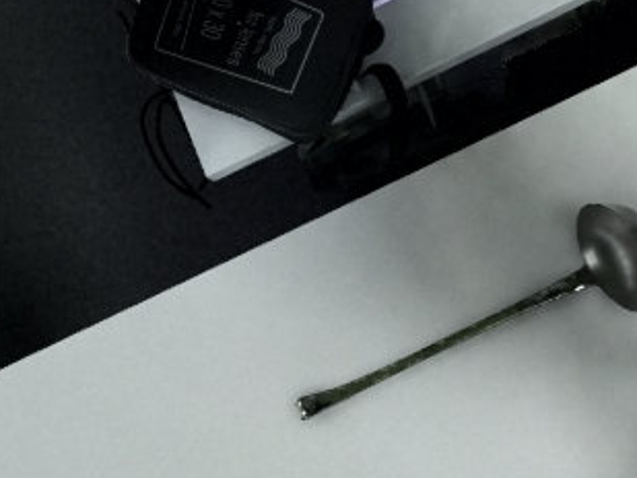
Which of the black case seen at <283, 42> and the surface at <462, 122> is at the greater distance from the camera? surface at <462, 122>
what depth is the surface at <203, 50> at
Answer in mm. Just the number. 703
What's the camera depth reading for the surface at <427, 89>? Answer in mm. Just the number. 1204
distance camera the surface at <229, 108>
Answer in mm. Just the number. 747
